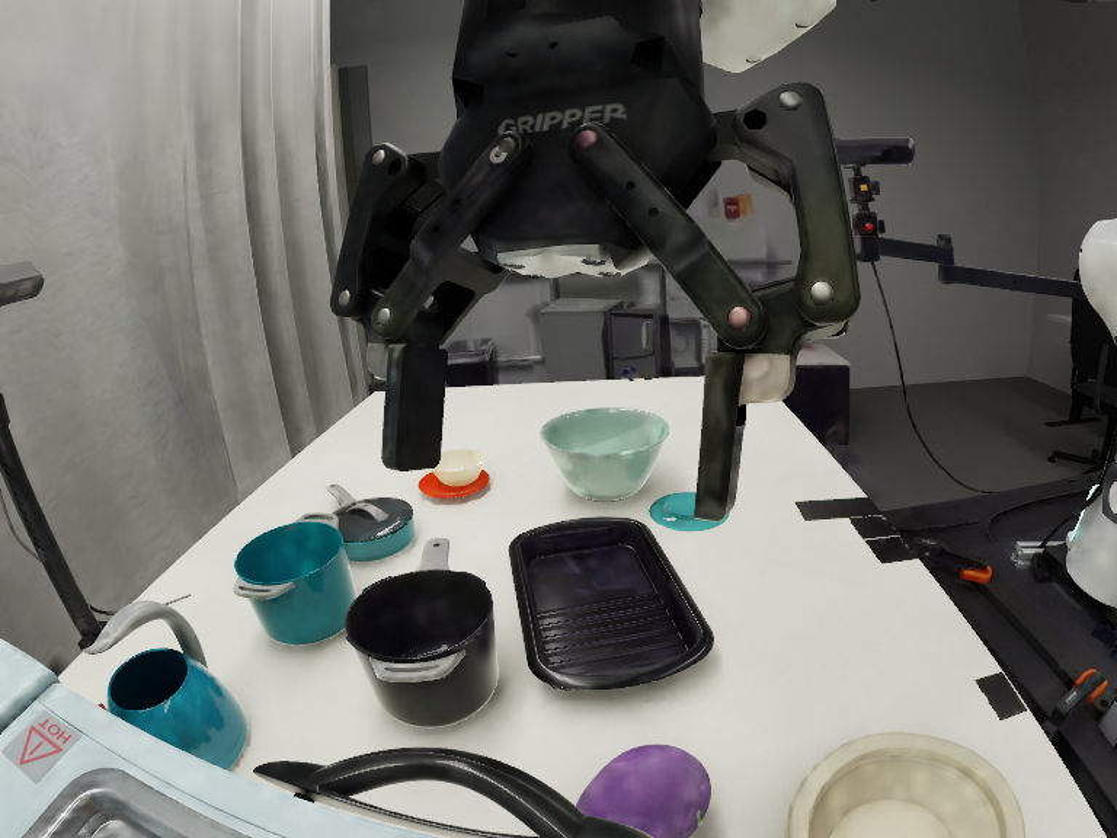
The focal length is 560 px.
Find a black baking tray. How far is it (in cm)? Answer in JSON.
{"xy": [620, 636], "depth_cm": 46.6}
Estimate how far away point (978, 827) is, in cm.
20.8
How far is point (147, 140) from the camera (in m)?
0.691
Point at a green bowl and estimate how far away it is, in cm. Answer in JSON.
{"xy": [621, 457], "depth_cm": 64.8}
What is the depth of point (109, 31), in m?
0.528
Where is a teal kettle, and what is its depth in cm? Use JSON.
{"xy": [169, 709], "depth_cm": 29.3}
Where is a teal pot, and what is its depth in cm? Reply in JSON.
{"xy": [287, 595], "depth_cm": 43.6}
